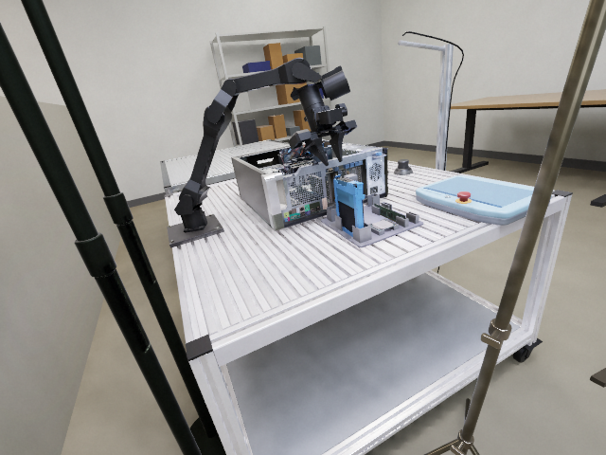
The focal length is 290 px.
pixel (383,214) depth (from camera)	862 millimeters
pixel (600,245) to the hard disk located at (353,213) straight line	1880 millimeters
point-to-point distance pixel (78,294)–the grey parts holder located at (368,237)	1629 millimeters
